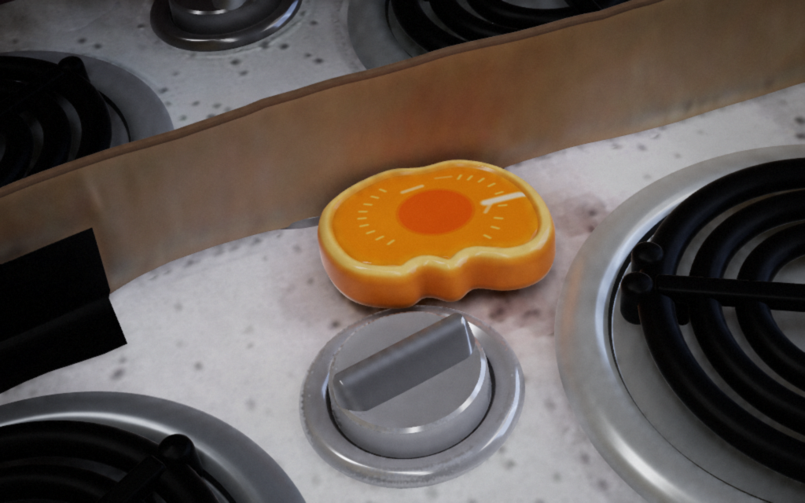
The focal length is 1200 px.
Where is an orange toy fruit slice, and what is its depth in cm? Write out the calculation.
Location: (488, 243)
Endpoints: (320, 251), (550, 215)
Span in the image = √((550 - 320)² + (251 - 215)²) = 233 px
Physical span ≈ 6.0 cm
Distance = focal length · physical span / span in the image = 1200 · 6.0 / 233 = 30.9 cm
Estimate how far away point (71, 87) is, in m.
0.383
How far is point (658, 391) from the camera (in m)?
0.283
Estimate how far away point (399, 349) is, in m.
0.283
